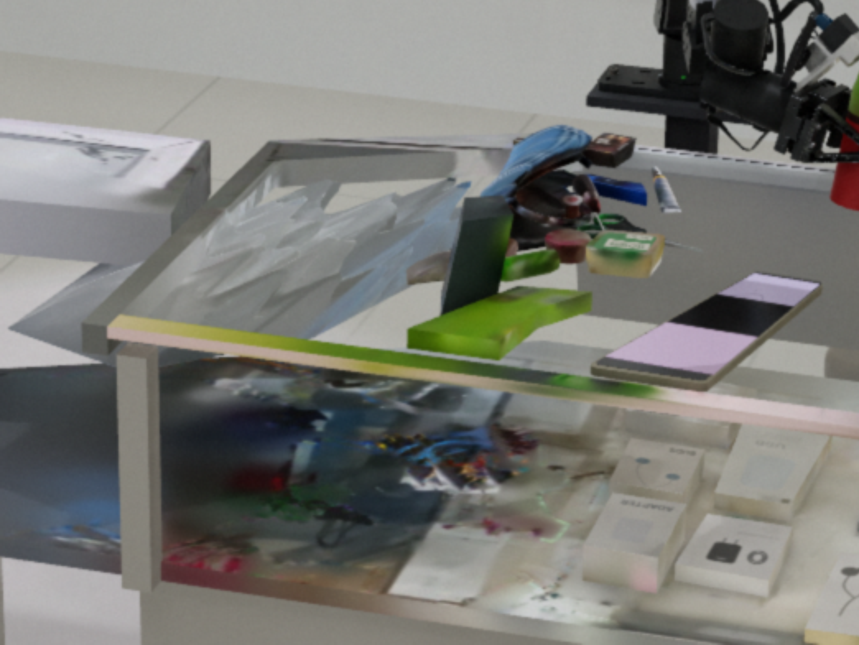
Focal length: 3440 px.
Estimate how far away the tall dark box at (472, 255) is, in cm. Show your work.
True size ~ 5.3 cm
Endpoints: (450, 250), (503, 263)
Size in pixels = sqrt((503 - 450)**2 + (263 - 250)**2) = 55 px
Depth = focal length * true size / size in pixels = 3440 * 5.3 / 55 = 331.5 cm
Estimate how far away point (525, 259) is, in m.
3.334
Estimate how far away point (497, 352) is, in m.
3.157
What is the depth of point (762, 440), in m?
3.584
